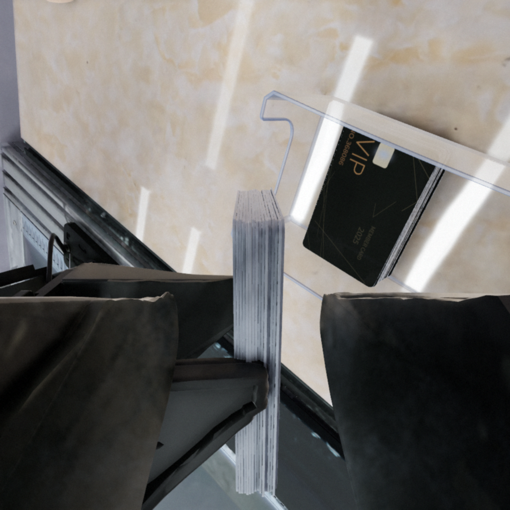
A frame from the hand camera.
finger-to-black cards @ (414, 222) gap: 17.0 cm
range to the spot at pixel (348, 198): 22.7 cm
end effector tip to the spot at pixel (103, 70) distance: 38.9 cm
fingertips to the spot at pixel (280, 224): 1.6 cm
